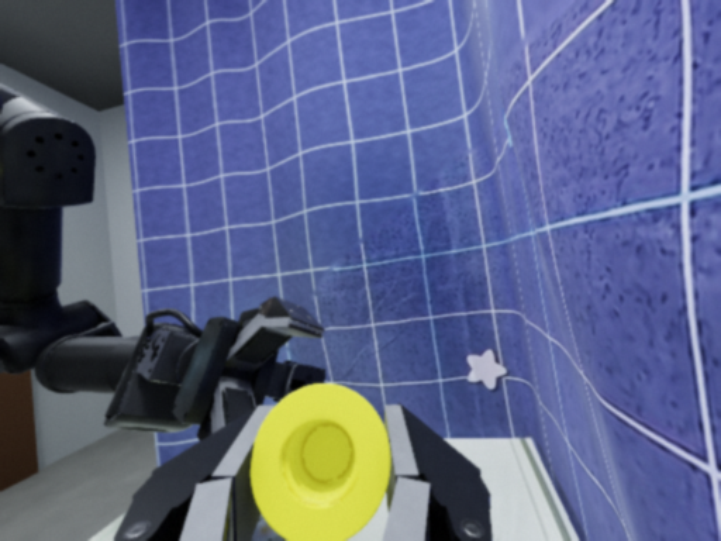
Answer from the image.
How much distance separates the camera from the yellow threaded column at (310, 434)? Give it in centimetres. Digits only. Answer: 11
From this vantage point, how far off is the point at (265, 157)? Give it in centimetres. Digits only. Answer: 65
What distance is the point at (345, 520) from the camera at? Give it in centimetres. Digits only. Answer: 8
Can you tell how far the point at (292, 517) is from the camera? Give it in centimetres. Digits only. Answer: 8
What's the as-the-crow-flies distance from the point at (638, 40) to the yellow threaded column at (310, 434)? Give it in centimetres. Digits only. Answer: 23
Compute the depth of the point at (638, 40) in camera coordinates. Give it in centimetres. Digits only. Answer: 14
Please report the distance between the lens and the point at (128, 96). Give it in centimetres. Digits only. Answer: 69
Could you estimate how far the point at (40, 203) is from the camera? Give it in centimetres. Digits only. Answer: 36
